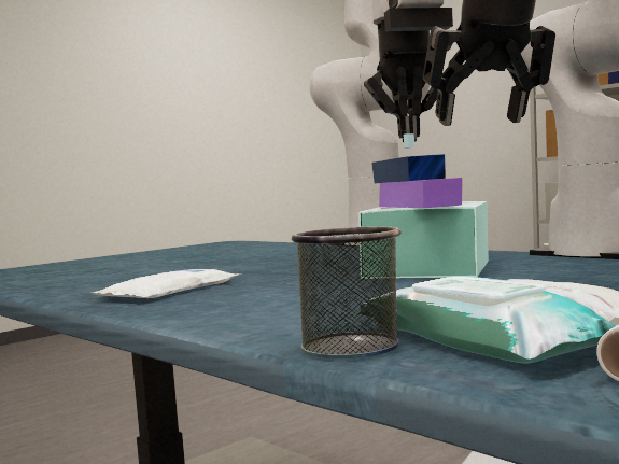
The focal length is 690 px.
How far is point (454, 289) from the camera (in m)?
0.57
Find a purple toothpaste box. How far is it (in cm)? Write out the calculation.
Location: (402, 192)
Edges: (419, 179), (421, 207)
Span in pixels = sqrt((421 - 419)**2 + (207 - 179)**2) = 28 px
Real span ~ 3.7 cm
Depth = focal length * real span / span in pixels = 690 * 3.7 / 28 = 91.2 cm
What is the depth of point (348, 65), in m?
1.42
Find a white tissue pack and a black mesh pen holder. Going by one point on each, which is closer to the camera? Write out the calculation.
White tissue pack: pixel (152, 284), depth ~ 90.9 cm
Black mesh pen holder: pixel (350, 271), depth ~ 53.9 cm
Comparison: 53.9 < 90.9
Closer to the camera: black mesh pen holder
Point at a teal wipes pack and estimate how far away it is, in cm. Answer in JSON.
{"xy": [490, 329], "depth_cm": 51.3}
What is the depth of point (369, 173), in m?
1.42
